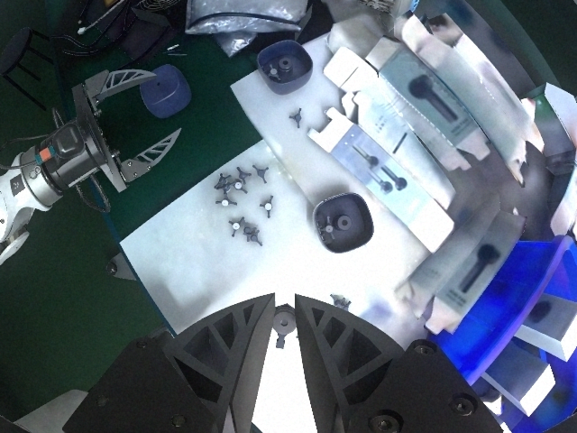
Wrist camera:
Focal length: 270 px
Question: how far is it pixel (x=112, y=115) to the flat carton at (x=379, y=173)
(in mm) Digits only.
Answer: 534

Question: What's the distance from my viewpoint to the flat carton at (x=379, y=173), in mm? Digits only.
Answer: 438

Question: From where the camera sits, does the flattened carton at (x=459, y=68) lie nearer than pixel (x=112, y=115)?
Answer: Yes

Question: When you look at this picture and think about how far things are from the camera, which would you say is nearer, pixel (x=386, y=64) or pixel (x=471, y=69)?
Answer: pixel (x=471, y=69)

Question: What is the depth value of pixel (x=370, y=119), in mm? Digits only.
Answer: 440

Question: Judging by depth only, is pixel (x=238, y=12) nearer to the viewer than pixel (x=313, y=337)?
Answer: No

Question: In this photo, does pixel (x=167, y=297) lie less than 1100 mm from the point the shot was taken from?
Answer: Yes

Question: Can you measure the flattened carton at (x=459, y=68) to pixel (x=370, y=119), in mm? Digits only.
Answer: 180

